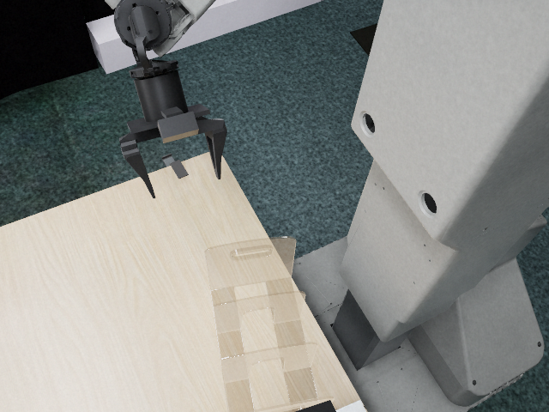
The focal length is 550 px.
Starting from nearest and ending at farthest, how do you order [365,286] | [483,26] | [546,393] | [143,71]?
[483,26] < [143,71] < [365,286] < [546,393]

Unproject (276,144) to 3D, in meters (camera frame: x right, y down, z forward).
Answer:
(0.008, -0.212, 1.910)

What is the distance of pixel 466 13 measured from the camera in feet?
1.406

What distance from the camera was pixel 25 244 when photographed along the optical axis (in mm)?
957

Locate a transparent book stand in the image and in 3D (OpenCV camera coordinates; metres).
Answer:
[231,269], at (-0.068, 0.101, 0.878)

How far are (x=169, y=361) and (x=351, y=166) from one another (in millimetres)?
1161

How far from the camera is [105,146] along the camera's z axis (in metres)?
1.864

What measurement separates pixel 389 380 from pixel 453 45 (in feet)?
3.159

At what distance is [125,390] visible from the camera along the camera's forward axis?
0.840 m

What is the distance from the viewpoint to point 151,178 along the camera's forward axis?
1043 mm

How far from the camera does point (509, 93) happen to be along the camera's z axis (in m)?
0.418

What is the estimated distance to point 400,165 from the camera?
603 mm

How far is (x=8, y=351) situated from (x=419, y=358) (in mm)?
867

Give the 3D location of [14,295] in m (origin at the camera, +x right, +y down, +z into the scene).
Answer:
(-0.423, 0.146, 0.908)

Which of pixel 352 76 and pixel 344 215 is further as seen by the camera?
pixel 352 76

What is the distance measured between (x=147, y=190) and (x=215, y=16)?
1.263 m

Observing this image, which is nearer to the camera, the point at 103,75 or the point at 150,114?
the point at 150,114

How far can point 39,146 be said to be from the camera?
6.063ft
